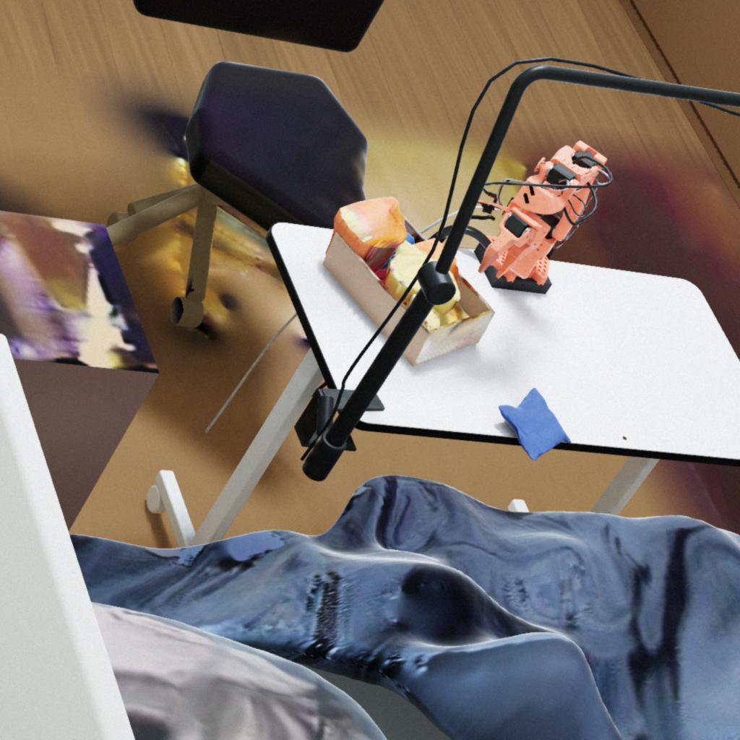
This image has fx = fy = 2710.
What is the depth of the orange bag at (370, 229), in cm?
391.4
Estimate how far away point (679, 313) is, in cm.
424.2
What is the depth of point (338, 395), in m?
3.60
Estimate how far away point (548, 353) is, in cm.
399.6
